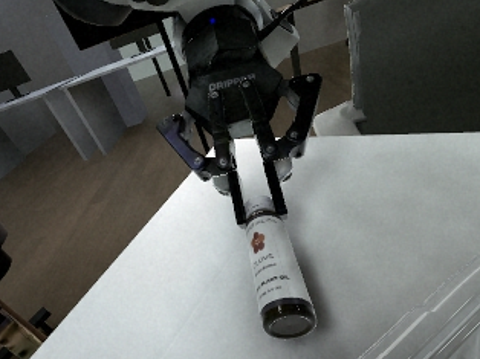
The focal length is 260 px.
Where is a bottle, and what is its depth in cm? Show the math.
Location: (269, 242)
Edge pixels: (257, 195), (293, 338)
Apparent span = √((293 − 257)² + (338 − 195)²) = 147 px
Actual span ≈ 7.8 cm
Distance = focal length × actual span ÷ apparent span = 260 × 7.8 ÷ 147 = 13.8 cm
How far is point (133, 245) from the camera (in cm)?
21.6
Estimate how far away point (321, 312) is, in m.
0.129
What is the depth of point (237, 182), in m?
0.175
